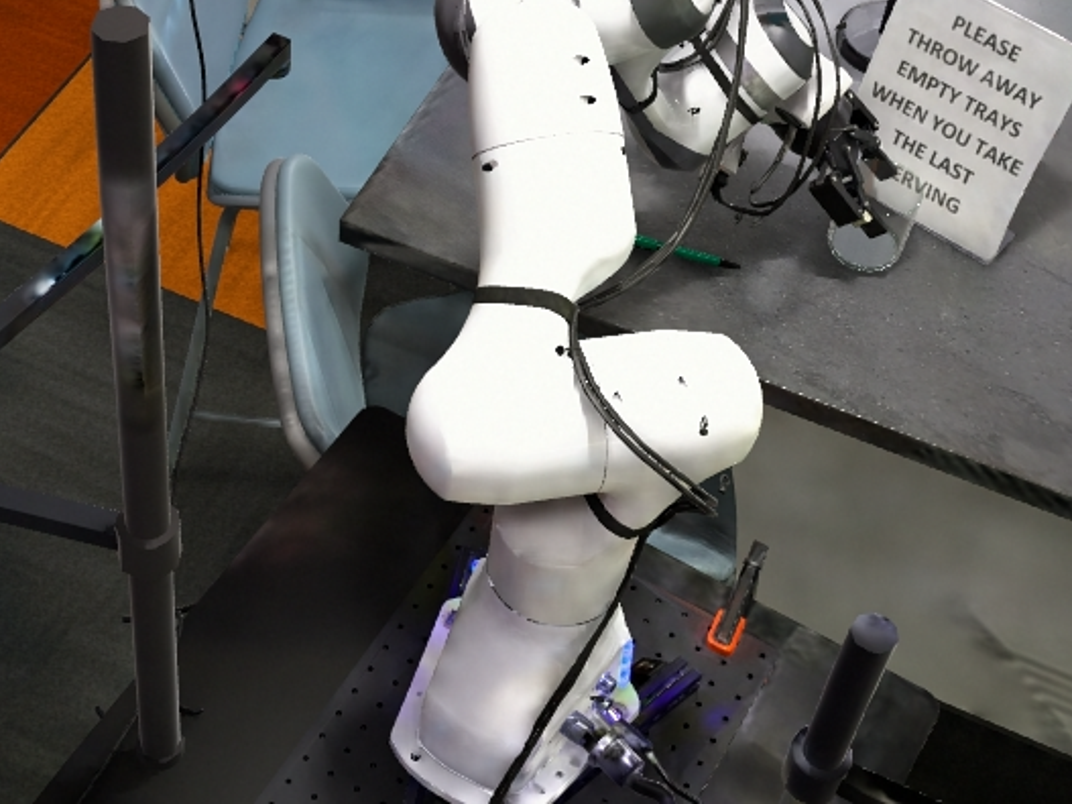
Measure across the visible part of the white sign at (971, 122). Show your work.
Actual span ~ 20.5 cm
Opposite edges: (864, 76), (1045, 154)
Span in pixels = sqrt((1045 - 864)**2 + (154 - 76)**2) = 197 px
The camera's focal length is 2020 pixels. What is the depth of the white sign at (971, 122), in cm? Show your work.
Distance from the camera = focal length * actual span / span in pixels = 2020 * 20.5 / 197 = 210.2 cm
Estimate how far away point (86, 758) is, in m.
1.697
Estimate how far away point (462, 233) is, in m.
2.127
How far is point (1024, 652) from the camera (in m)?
2.649
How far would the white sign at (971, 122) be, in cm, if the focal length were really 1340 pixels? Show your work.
Distance from the camera = focal length * actual span / span in pixels = 1340 * 20.5 / 197 = 139.4 cm
